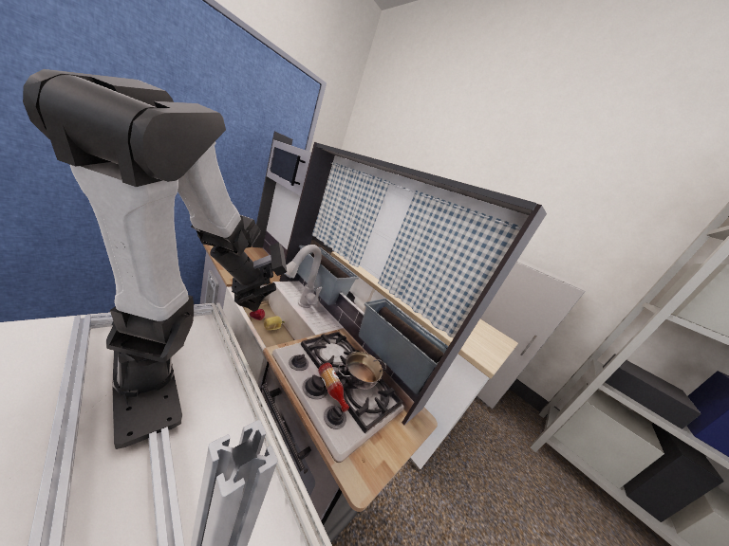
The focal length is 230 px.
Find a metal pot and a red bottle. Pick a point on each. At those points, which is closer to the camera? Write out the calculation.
Metal pot: at (364, 376), depth: about 57.4 cm
Red bottle: at (333, 390), depth: about 49.2 cm
Compare the depths: 49.2 < 57.4
Closer: red bottle
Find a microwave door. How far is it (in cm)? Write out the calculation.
Location: (291, 157)
Opposite edges: (282, 185), (292, 146)
Size in the image = sqrt((292 - 282)^2 + (185 - 146)^2) = 40 px
Real size: about 14.8 cm
Distance = focal length * real size / size in the image = 230 * 14.8 / 40 = 85.1 cm
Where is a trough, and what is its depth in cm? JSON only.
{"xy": [328, 292], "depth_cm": 78.1}
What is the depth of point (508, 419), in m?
1.44
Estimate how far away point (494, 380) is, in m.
1.40
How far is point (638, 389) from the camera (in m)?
1.07
